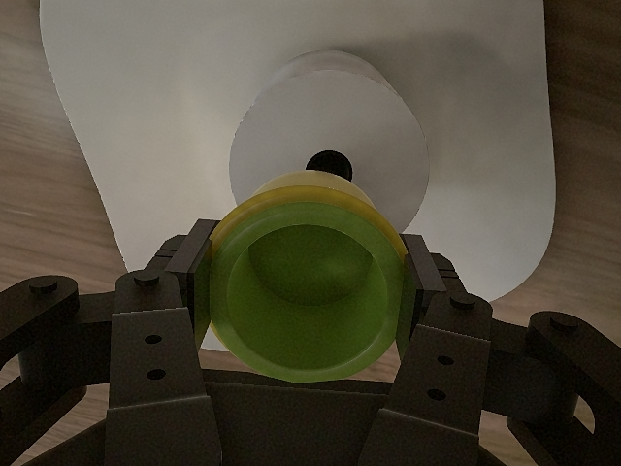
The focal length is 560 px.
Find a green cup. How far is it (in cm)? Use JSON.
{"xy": [331, 306], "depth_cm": 17.4}
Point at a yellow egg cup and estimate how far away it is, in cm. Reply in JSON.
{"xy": [299, 192], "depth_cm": 13.2}
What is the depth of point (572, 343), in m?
0.101
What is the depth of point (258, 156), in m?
0.193
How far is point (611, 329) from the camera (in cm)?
31.5
